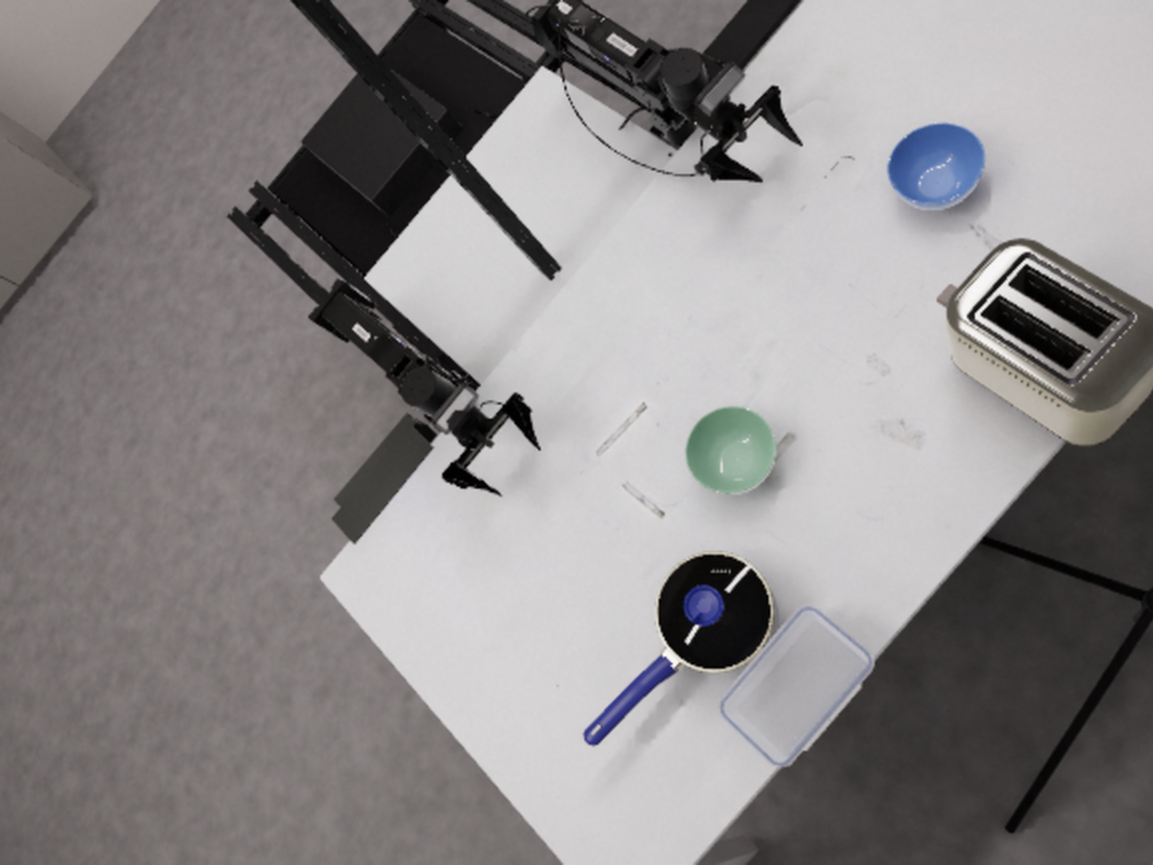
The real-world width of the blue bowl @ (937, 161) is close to fourteen centimetres.
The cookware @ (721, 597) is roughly sixteen centimetres across.
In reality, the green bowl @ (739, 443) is thirteen centimetres wide.
